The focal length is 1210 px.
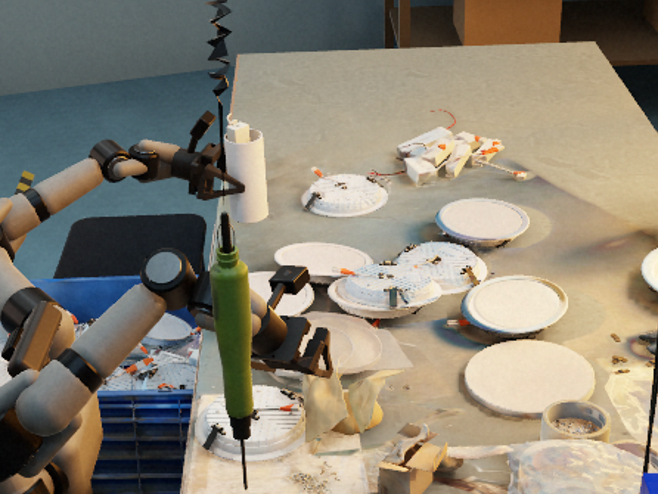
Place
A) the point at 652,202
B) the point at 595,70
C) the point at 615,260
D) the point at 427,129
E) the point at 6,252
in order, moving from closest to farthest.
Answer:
1. the point at 6,252
2. the point at 615,260
3. the point at 652,202
4. the point at 427,129
5. the point at 595,70

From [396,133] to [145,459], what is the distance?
0.975 metres

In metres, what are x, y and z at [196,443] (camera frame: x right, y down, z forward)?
(-0.193, 0.287, 1.757)

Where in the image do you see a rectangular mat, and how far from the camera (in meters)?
(213, 479), 1.681 meters

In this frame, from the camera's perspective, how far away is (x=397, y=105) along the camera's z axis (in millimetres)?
2938

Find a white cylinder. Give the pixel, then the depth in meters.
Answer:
(242, 140), 2.190 meters

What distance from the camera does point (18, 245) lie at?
2.144 metres

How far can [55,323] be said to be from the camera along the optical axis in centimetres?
181.8

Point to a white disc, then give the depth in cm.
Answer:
(326, 193), 245.2 cm

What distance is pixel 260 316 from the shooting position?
5.079 feet

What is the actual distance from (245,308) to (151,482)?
41.31 inches

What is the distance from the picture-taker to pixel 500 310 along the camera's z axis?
2016 mm

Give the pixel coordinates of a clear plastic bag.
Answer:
(577,485)

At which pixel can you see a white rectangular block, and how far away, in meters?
[406,149], 2.634 meters

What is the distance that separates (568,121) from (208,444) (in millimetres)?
1427

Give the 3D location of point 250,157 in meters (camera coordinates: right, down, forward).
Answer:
(-0.142, -0.162, 2.169)

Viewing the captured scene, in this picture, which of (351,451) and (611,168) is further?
(611,168)

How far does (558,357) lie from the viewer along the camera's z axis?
190.1cm

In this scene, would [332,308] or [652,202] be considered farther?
[652,202]

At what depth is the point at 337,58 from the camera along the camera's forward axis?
3.260 meters

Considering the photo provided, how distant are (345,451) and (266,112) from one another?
135.4cm

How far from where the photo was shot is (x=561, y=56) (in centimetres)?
321.8
